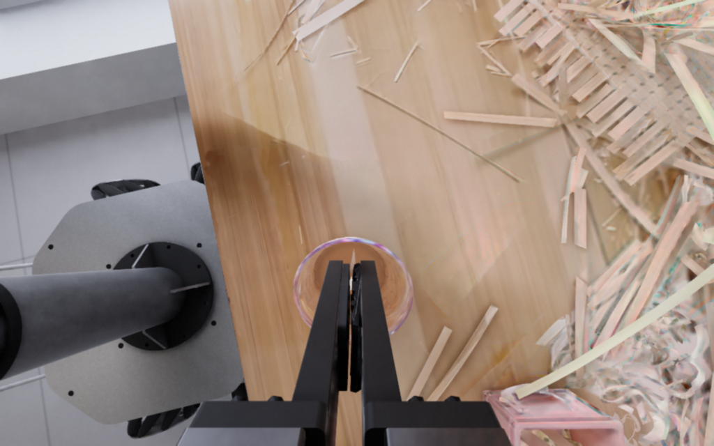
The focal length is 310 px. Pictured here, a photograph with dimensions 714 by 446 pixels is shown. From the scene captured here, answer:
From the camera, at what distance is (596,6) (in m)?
0.308

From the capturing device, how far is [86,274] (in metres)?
0.510

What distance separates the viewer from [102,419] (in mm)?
710

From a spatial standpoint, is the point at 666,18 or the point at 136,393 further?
the point at 136,393

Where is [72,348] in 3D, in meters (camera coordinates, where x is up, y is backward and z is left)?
(-0.181, -0.452, 0.412)

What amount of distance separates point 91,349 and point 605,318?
0.981 m

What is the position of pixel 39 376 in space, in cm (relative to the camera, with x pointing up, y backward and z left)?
(-44.9, -91.2, 92.7)

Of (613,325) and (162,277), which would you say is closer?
(613,325)

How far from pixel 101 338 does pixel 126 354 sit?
0.917ft

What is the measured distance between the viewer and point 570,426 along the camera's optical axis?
25.2 centimetres

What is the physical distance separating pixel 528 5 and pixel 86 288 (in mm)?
710

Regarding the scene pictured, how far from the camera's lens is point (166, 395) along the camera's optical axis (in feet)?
2.349

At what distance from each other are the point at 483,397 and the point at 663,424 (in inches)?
6.23

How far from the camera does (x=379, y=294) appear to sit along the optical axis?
0.114 metres

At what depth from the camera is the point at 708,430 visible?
30.2 centimetres

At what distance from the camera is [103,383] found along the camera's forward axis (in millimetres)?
718

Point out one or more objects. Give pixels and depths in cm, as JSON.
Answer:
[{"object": "unfinished woven basket", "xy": [636, 5], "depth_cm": 32.6}, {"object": "pale bamboo strip", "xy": [445, 333], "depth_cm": 31.9}]

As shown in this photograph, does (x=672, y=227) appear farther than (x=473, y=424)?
Yes
